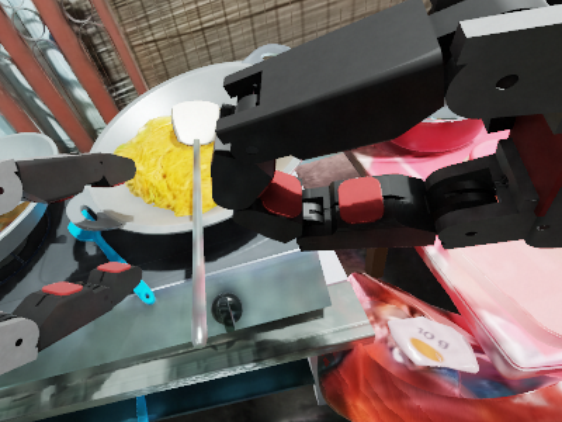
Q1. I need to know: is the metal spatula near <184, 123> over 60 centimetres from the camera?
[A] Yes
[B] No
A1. B

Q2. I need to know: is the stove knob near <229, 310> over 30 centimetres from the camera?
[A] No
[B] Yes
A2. B

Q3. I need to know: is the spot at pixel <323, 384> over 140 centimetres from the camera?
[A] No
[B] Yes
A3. A

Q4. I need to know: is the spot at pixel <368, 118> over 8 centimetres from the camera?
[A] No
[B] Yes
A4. B

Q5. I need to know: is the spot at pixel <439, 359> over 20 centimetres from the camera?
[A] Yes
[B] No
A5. A

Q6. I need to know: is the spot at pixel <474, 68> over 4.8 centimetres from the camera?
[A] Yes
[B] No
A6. A

